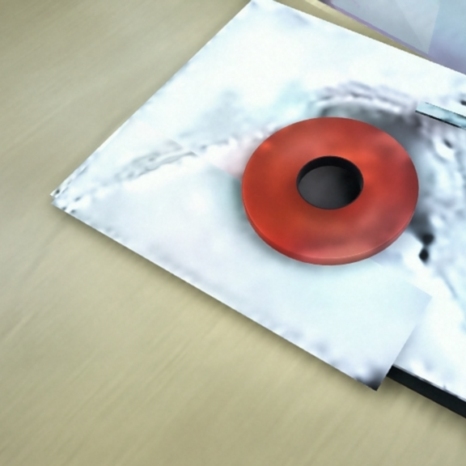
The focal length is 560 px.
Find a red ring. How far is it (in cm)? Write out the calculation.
Position in the image: (385, 171)
Endpoints: (242, 191), (418, 191)
Apparent size = 418 - 242 = 176 px
Actual size: about 9.7 cm
Depth = focal length * actual size / apparent size = 560 * 9.7 / 176 = 30.9 cm
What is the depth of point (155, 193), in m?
0.316
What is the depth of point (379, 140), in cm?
32.4
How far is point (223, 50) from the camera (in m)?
0.375
